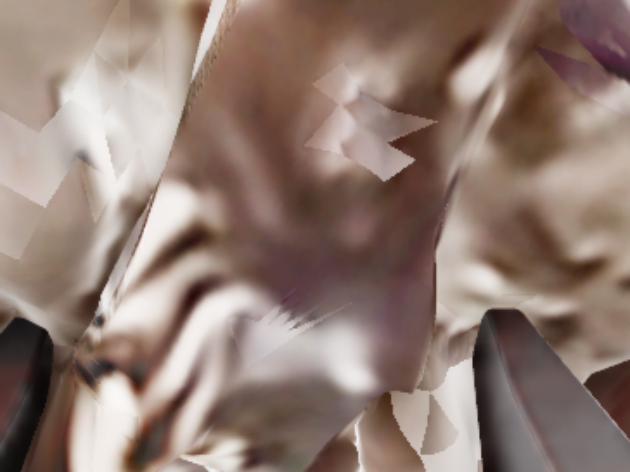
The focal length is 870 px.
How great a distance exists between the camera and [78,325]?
9.5 cm

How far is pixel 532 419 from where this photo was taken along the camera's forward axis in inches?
3.41

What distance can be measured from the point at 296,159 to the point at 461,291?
0.087ft

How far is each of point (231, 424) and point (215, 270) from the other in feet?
0.06

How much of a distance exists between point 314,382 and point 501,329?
22 millimetres

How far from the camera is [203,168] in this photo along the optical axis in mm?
89

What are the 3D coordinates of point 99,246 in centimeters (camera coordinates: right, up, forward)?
(-2.3, -0.1, 9.0)

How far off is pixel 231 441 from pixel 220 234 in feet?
0.08

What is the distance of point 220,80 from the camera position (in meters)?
0.09

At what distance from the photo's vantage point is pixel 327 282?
3.56 inches

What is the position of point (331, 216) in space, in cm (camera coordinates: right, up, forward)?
(0.2, 0.2, 8.7)

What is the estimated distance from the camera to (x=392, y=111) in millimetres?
97

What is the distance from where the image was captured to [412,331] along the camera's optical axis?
0.301ft

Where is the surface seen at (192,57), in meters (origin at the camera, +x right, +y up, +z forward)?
(-0.013, 0.019, 0.091)

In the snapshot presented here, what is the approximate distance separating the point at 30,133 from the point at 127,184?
0.01m

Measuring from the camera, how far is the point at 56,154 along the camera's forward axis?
3.39 inches

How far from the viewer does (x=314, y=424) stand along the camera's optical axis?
9.6cm
